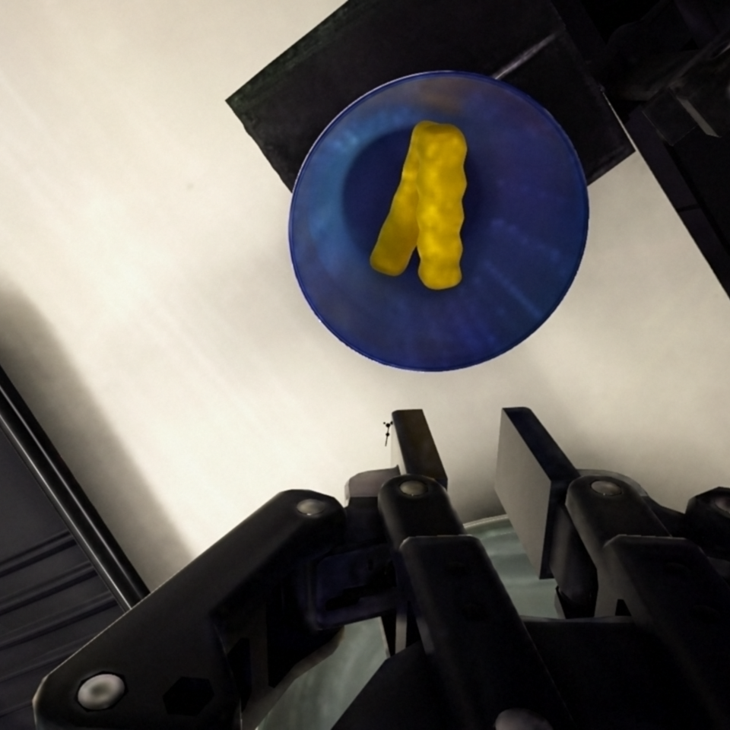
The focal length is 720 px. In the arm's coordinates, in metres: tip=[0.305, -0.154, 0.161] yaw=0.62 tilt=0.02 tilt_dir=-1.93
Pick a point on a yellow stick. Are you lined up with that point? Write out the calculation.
Yellow stick: pixel (444, 142)
Spot straight below the gripper: (412, 319)
Gap right in the picture: about 0.002 m
Gap up in the picture: about 0.068 m
Picture right, in the arm's axes = (cos(yaw), sin(yaw)) = (cos(0.62), sin(0.62)) = (0.814, 0.581)
Picture up, in the arm's axes = (-sin(yaw), cos(yaw)) = (-0.581, 0.814)
Move = gap right * picture right + gap up * picture up = 0.002 * (0.814, 0.581) + 0.068 * (-0.581, 0.814) = (-0.038, 0.057) m
Goal = tip + move = (0.305, -0.154) + (-0.038, 0.057) = (0.267, -0.097) m
Length of the move = sqrt((-0.038)^2 + 0.057^2) = 0.069 m
Lined up (within 0.02 m)? 0.069 >= 0.02, so no
